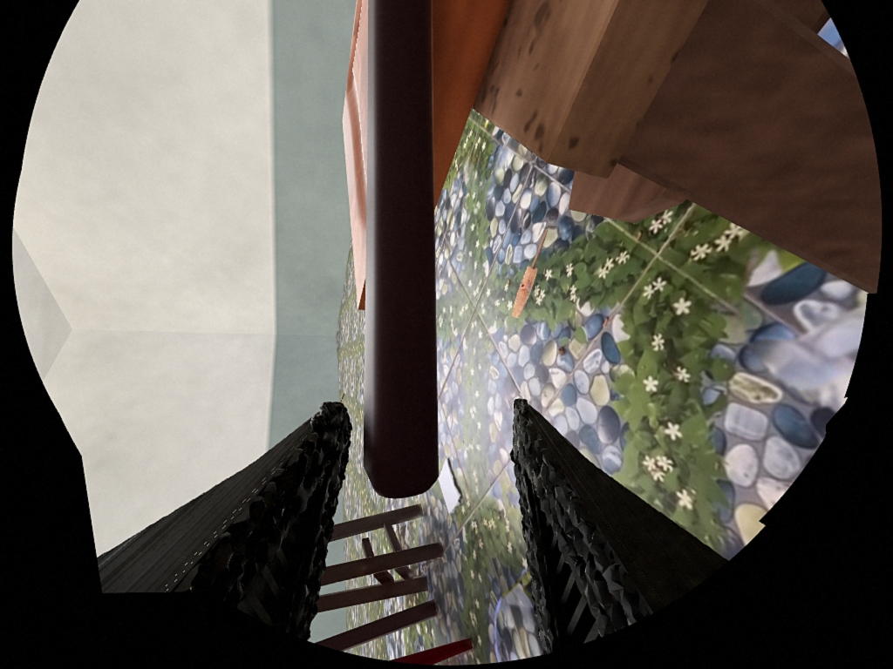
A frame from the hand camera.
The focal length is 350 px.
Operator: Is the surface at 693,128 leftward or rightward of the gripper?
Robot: Right, judging by the image.
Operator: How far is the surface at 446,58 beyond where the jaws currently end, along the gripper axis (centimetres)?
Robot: About 4.6 centimetres, forward only.
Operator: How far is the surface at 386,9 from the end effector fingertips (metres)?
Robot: Something like 0.102 metres.
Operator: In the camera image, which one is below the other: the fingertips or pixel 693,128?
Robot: The fingertips appear below pixel 693,128 in the camera image.
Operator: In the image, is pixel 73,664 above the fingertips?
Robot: No.
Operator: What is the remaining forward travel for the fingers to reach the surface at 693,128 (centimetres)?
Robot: About 1.9 centimetres along the axis.
